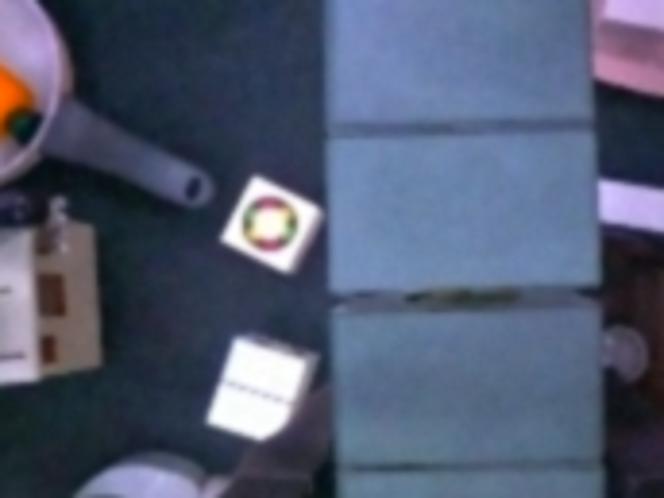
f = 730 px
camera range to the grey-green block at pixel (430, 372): 10 cm
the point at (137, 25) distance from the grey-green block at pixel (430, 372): 37 cm
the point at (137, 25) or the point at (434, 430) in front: The point at (434, 430)
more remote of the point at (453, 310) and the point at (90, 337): The point at (90, 337)
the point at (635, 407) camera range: 11 cm
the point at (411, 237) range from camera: 10 cm
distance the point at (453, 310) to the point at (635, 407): 4 cm
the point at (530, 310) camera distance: 9 cm
